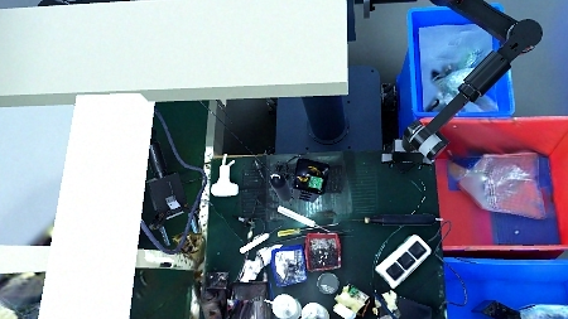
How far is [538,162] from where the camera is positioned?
6.863 ft

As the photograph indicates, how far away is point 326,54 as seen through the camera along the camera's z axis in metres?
0.678

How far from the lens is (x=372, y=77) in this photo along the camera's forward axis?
95.25 inches

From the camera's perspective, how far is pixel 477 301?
1965mm

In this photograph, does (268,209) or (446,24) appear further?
(446,24)

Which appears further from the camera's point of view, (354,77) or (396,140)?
(354,77)

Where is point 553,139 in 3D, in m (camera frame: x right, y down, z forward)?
(1.026, -0.077, 1.982)

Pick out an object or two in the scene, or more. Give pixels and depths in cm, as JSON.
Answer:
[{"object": "white plastic bottle", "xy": [293, 313], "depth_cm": 157.8}]

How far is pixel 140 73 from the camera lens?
0.713m

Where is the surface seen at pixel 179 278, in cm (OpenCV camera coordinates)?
(-35.2, 40.0, 182.3)

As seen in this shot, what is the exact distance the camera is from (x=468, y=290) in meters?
1.982

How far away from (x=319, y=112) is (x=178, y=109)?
1.770 feet

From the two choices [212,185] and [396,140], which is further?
[212,185]

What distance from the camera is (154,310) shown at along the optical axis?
180.4cm

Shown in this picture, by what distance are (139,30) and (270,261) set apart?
1.114m

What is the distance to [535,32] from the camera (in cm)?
131.8

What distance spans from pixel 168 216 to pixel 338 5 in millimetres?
1072

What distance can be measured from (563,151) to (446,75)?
0.522m
